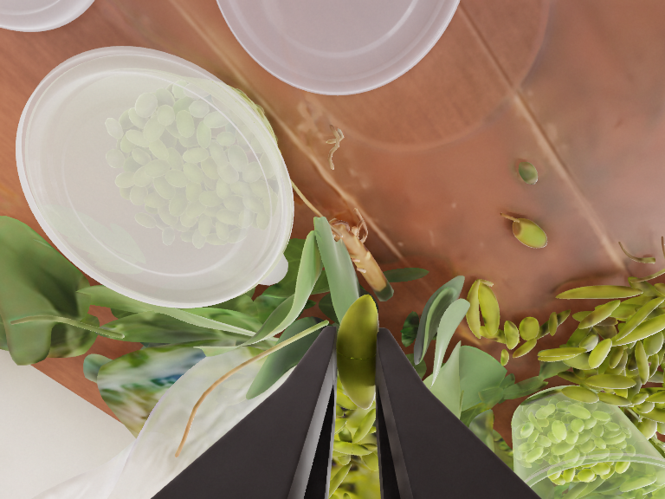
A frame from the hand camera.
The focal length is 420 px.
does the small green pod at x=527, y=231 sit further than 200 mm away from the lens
Yes
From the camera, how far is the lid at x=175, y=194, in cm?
18.4 cm
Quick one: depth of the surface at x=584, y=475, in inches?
12.8 in
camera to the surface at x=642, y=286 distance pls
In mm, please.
266 mm
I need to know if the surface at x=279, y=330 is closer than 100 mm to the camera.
No
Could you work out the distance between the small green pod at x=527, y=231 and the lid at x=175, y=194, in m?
0.196 m
